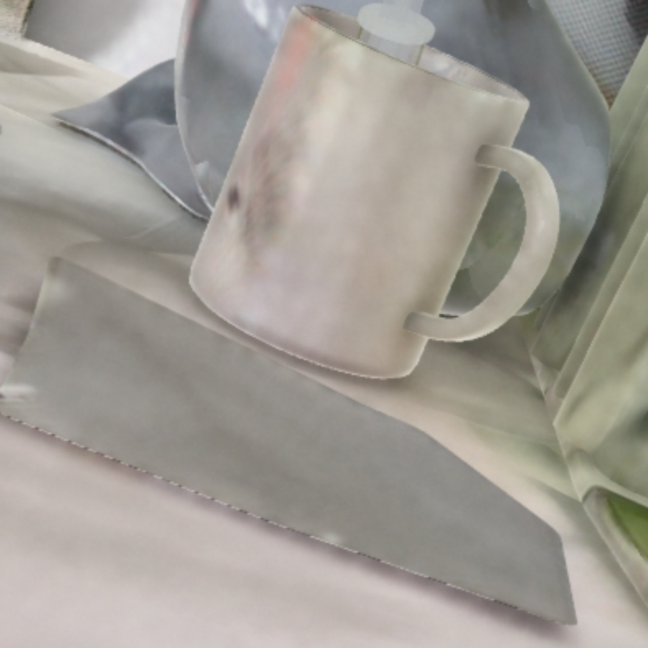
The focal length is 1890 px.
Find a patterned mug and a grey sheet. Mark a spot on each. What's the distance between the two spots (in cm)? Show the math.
Patterned mug: at (298, 270), depth ≈ 61.3 cm
Grey sheet: at (380, 497), depth ≈ 51.3 cm
Difference across the image ≈ 7.0 cm
Depth difference = 61.3 − 51.3 = 10.0 cm
Total distance = √(difference across the image² + depth difference²) = √(7.0² + 10.0²) = 12.2 cm
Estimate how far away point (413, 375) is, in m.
0.661
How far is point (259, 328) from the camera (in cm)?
62.1
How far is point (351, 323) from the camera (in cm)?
61.8
